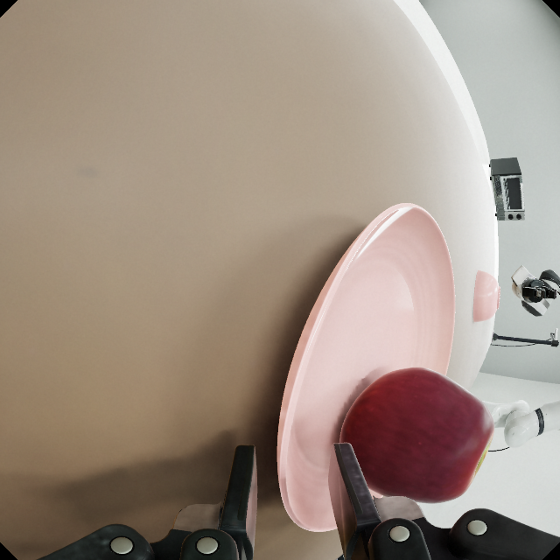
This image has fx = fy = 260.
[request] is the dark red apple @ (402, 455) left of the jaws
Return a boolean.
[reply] false
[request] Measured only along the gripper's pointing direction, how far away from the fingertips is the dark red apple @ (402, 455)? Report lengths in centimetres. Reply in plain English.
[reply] For the fingertips to be even with the dark red apple @ (402, 455), the arm must advance 1.2 centimetres.
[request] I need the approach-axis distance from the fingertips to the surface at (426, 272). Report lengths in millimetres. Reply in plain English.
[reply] The forward offset of the surface at (426, 272) from the gripper's fingertips along the gripper's axis is 101 millimetres.
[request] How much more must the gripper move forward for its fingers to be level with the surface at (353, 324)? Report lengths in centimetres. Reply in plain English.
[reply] Projected onto the approach axis, the distance from the fingertips to the surface at (353, 324) comes to 5.8 centimetres.
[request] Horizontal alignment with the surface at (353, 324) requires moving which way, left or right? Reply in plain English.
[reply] To bring the tool in line with the surface at (353, 324), nudge it right.
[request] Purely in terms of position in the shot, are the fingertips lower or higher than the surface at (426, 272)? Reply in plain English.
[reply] In the shot, the fingertips appear lower than the surface at (426, 272).
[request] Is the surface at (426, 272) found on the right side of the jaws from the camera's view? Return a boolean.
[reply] true
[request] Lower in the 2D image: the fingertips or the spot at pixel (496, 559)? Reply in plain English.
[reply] In the 2D image, the spot at pixel (496, 559) appears lower than the fingertips.
